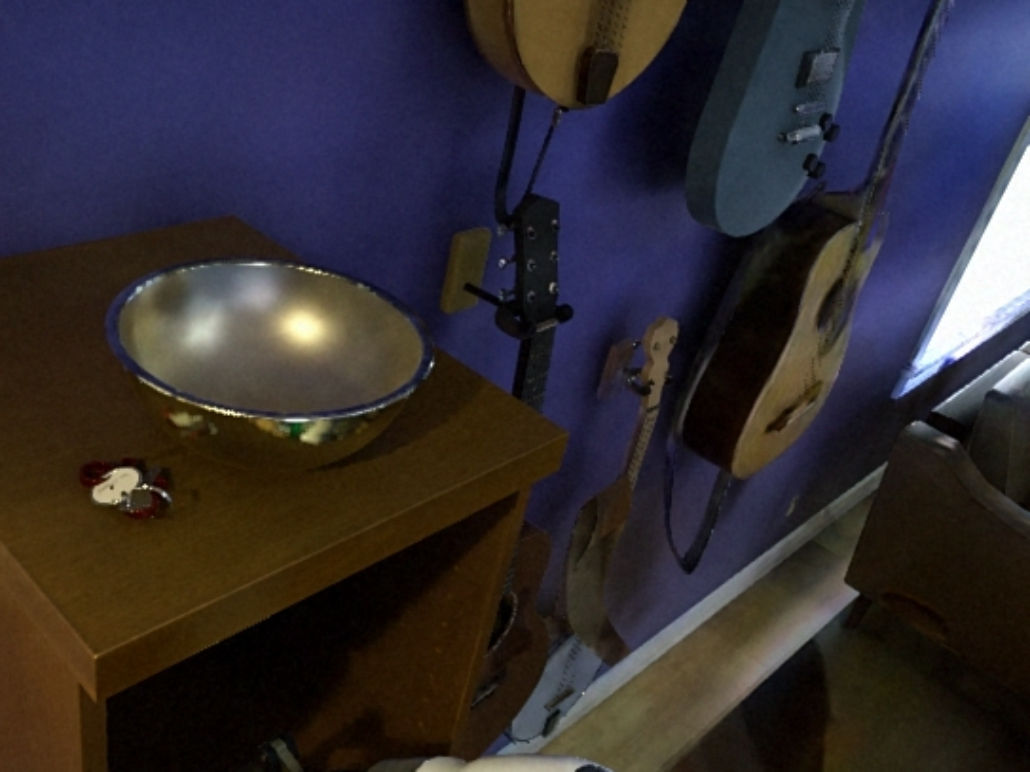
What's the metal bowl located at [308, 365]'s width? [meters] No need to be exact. About 0.2 m
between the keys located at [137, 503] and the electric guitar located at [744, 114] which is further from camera The electric guitar
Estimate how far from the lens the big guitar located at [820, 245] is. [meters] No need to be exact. About 1.5 m
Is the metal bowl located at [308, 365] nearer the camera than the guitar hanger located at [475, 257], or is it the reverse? The metal bowl
